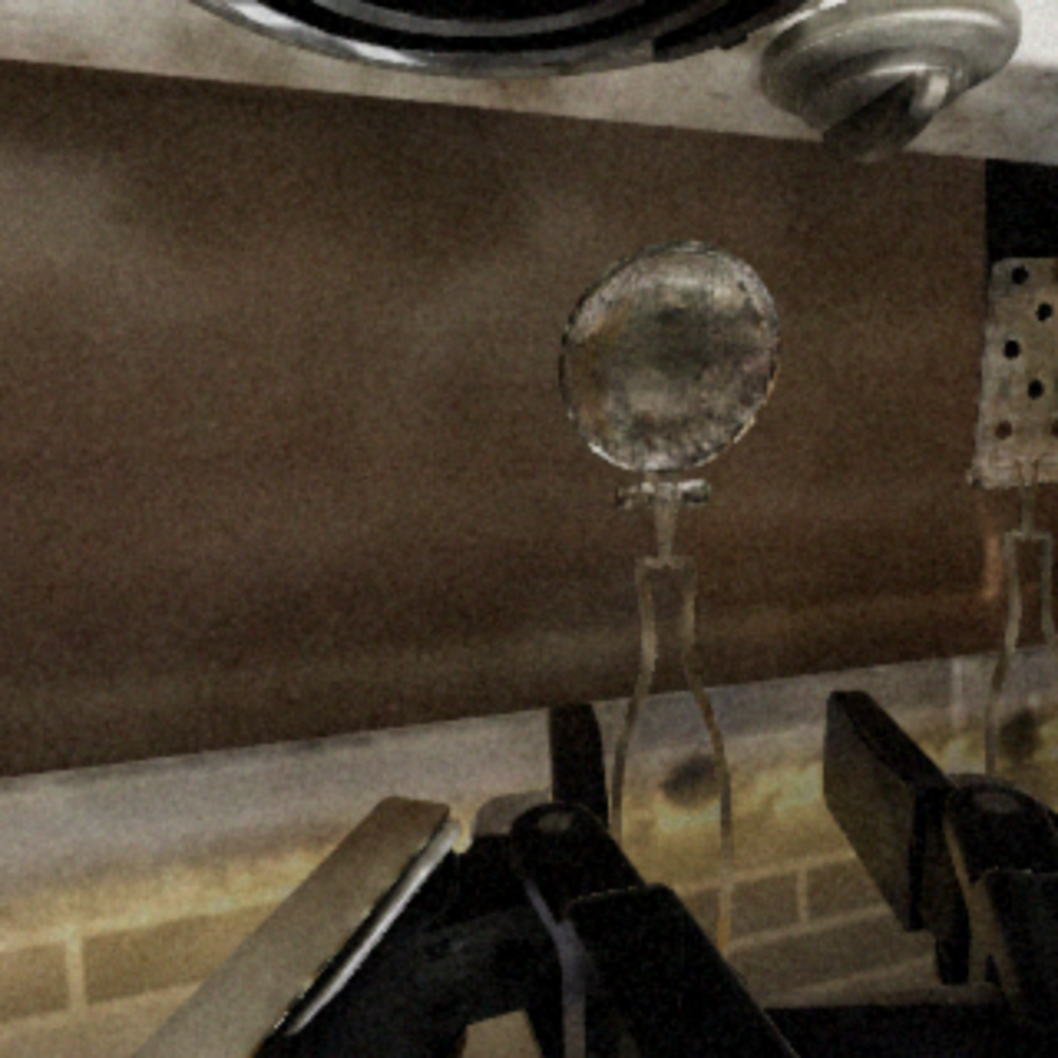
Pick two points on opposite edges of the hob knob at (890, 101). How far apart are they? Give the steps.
Real size: about 2.2 cm
Edges: (866, 53), (910, 142)
Size in the image = sqrt((910 - 866)^2 + (142 - 53)^2) = 99 px
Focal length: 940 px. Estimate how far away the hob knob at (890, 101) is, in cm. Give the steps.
Depth = focal length * real size / size in the image = 940 * 2.2 / 99 = 20.9 cm
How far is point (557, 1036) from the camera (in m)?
0.11
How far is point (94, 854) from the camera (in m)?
0.18
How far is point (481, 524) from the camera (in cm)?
23.3
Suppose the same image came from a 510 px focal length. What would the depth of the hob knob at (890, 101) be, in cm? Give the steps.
Depth = focal length * real size / size in the image = 510 * 2.2 / 99 = 11.3 cm
